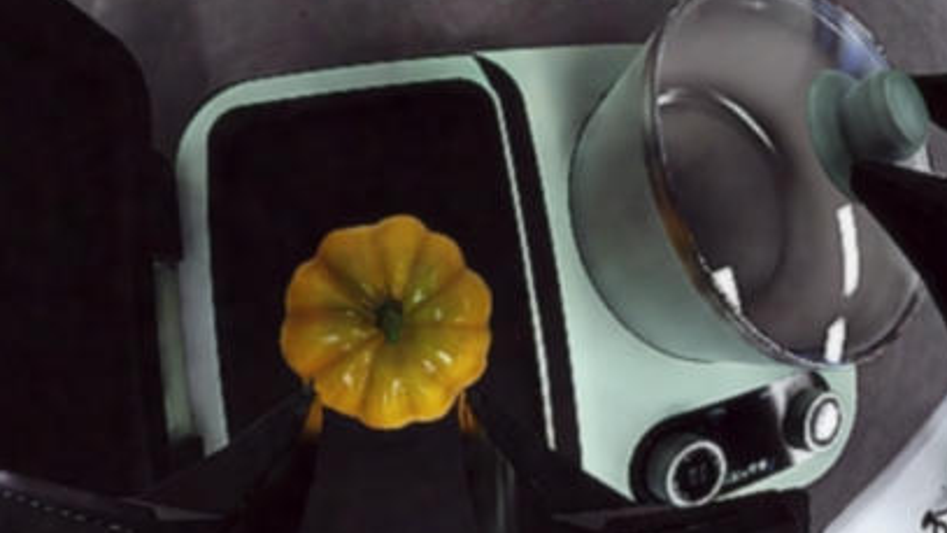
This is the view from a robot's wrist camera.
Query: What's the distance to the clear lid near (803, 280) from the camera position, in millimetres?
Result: 127 millimeters.
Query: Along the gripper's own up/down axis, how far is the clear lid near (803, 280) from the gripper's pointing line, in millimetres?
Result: 24 millimeters up.
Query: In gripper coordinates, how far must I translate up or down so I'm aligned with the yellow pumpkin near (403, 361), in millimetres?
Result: 16 millimeters down.
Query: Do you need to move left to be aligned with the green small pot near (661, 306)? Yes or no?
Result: No.
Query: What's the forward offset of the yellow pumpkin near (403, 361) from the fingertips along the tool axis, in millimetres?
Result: 52 millimeters.
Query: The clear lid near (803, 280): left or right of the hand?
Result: Right.
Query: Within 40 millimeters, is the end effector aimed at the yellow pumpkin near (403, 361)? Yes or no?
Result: Yes.
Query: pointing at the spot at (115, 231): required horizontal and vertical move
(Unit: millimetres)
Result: 110 millimeters to the left, 24 millimeters up.
